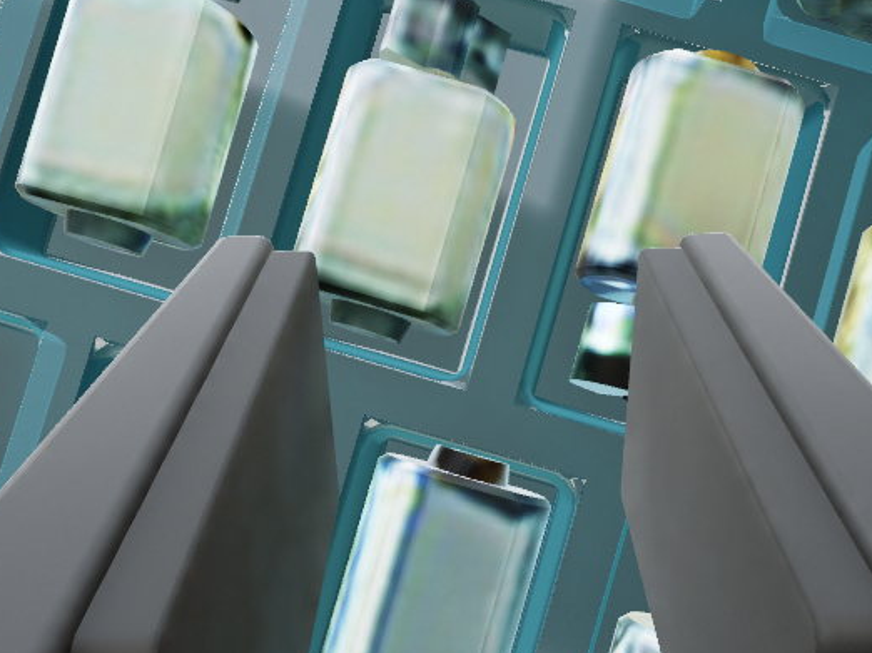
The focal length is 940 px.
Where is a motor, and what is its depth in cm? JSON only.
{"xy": [408, 174], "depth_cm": 9.8}
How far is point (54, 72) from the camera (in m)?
0.098
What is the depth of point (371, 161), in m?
0.098
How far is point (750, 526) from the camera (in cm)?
4.2
